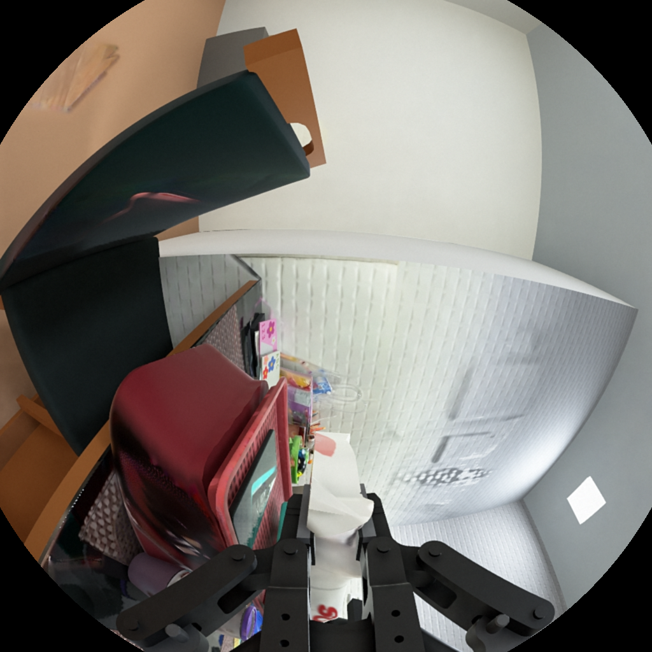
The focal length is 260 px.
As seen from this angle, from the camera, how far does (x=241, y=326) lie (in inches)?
20.59

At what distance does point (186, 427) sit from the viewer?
17.7 centimetres

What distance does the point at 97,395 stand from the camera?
0.400 meters

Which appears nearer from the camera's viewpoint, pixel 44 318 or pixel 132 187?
pixel 132 187

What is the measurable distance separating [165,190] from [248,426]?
288 mm

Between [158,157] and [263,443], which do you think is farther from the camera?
[263,443]

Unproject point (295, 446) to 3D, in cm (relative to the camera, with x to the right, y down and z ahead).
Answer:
(-7.0, 27.9, 55.1)

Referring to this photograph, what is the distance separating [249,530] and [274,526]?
158mm

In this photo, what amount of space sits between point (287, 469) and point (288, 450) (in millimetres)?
39

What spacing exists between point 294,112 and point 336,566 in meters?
0.335

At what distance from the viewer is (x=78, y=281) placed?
34.3 centimetres

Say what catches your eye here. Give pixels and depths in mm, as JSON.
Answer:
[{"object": "black phone", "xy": [246, 513], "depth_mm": 178}]

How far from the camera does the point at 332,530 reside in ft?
0.244

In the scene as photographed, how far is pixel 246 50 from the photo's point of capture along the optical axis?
8.9cm

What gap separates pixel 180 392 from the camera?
20.6cm

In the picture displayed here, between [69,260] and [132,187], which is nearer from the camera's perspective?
[132,187]

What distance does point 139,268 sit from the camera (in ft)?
1.794

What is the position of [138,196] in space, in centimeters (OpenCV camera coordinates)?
(-21.5, -14.8, 21.3)
